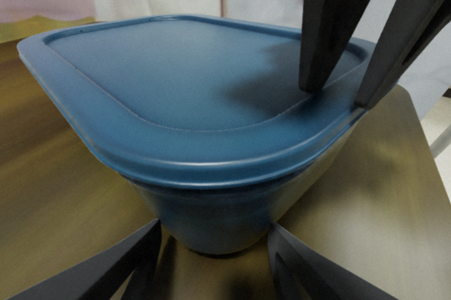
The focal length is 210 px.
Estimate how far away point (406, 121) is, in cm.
24.0
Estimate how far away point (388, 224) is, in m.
0.144
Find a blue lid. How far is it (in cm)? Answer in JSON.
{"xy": [145, 73], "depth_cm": 11.1}
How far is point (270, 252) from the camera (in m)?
0.108
